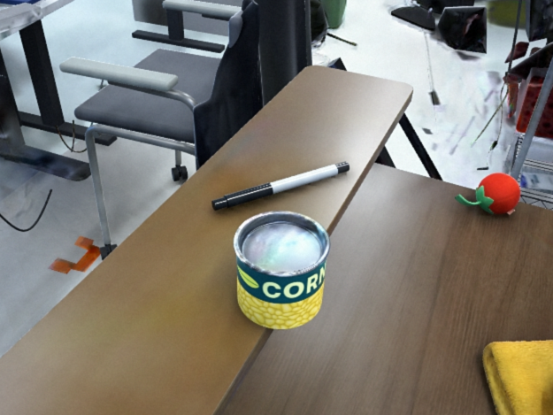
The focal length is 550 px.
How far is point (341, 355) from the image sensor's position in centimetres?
52.6

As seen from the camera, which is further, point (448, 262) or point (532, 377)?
point (448, 262)

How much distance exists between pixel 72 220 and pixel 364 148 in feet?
4.65

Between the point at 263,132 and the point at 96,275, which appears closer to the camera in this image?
the point at 96,275

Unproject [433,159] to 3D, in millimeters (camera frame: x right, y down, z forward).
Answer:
(612, -186, 2134)

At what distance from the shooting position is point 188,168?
203.3 cm

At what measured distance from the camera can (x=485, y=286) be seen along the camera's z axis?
0.60m

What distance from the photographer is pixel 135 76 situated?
119.1 centimetres

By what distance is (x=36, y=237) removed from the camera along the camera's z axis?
5.591ft

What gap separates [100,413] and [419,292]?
0.37 m

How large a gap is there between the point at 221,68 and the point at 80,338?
33.56 inches

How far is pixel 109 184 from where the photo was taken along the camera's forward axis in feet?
6.36

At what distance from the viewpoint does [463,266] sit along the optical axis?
2.056 ft

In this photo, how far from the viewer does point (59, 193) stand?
6.196 ft

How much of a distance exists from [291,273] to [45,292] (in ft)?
4.45

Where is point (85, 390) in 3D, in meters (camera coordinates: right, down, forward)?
(-0.120, 0.115, 0.345)

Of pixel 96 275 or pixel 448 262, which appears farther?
pixel 448 262
